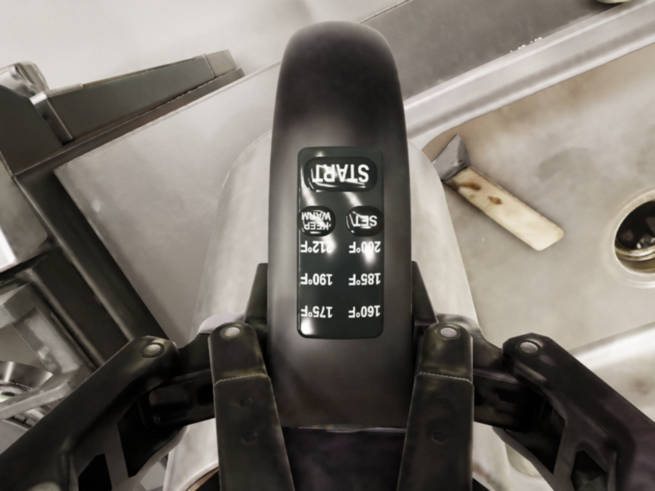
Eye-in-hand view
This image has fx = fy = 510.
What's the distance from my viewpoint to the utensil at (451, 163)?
about 19.3 inches
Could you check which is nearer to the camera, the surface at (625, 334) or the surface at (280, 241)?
the surface at (280, 241)
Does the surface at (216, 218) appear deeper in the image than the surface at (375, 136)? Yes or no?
yes
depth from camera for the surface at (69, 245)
about 14.1 inches
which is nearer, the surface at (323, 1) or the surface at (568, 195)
the surface at (568, 195)
